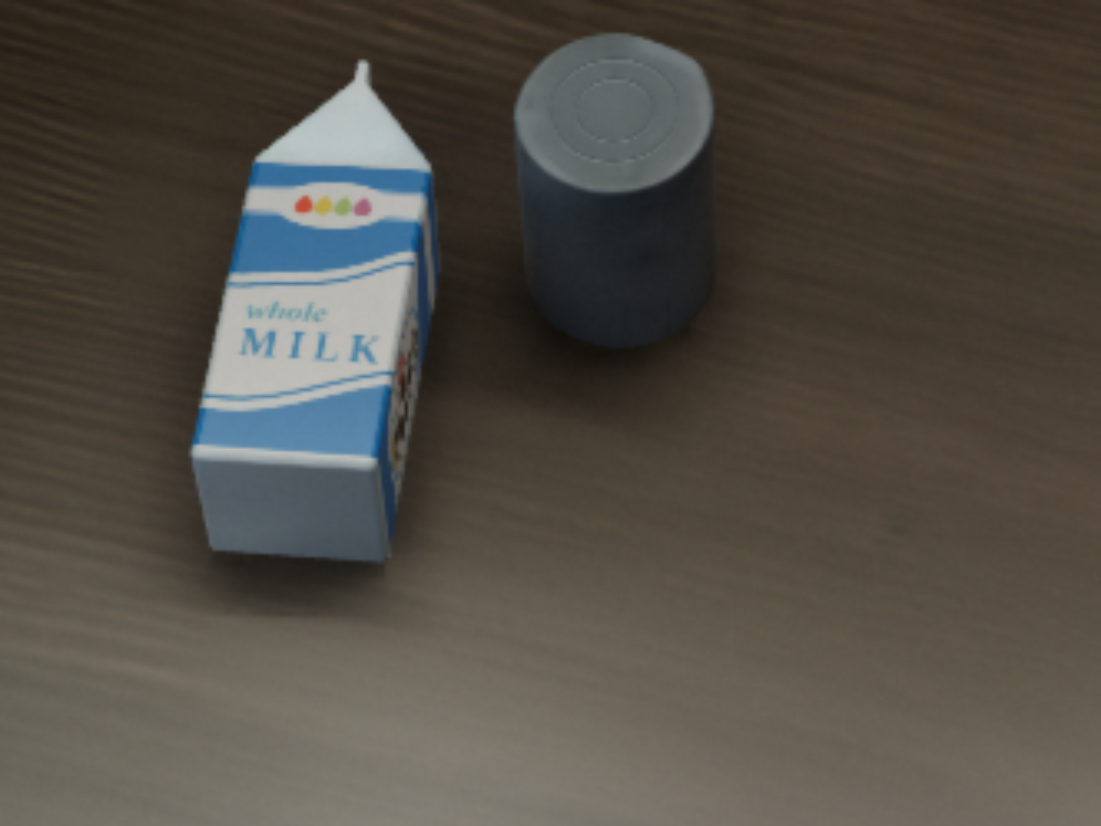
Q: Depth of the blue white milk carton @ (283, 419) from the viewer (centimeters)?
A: It's roughly 85.8 cm from the lens.
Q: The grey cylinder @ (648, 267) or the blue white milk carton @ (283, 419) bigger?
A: my pick is the blue white milk carton
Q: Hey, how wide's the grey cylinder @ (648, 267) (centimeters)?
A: Just about 4.2 cm.
